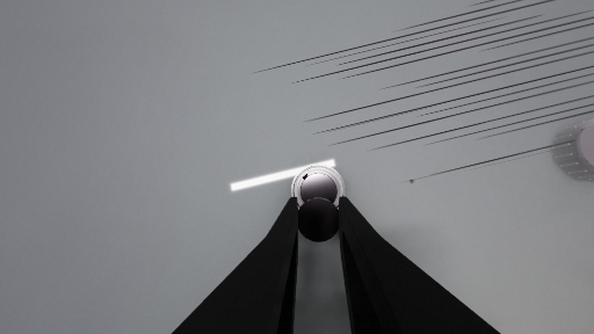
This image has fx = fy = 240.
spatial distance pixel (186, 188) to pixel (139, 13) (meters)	0.12
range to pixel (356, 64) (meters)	0.15
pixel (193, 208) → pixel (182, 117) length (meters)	0.06
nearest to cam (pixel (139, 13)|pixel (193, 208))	pixel (193, 208)
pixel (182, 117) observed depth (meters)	0.15
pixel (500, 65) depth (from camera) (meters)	0.14
